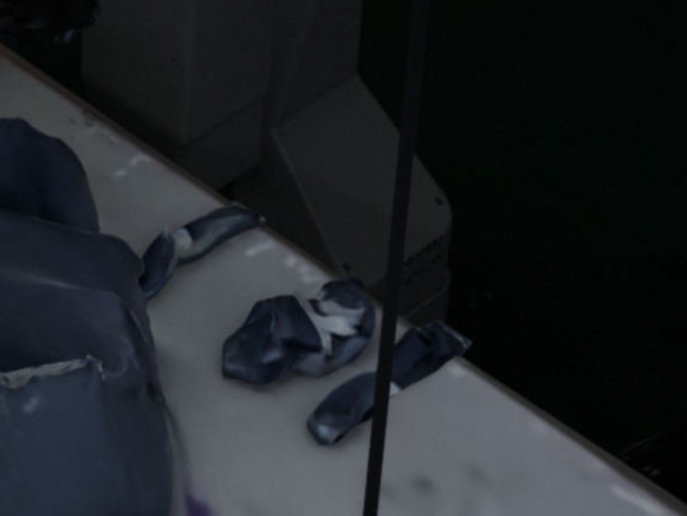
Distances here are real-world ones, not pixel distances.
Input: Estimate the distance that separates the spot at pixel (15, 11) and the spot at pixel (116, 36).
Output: roughly 2.3 feet
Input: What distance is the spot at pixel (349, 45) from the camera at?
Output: 14.9 feet, roughly.
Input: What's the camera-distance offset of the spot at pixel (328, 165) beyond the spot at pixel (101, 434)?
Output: It's 3.1 feet farther away.
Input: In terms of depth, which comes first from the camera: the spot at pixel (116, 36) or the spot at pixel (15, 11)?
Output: The spot at pixel (15, 11), by the look of it.
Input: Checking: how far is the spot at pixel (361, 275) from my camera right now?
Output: It's about 14.7 feet away.
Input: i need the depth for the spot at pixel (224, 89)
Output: Close to 14.0 feet.
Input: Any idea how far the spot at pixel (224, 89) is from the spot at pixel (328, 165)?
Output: It comes to 1.0 feet.
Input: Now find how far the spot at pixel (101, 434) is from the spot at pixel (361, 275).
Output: Best guess: 3.2 feet.
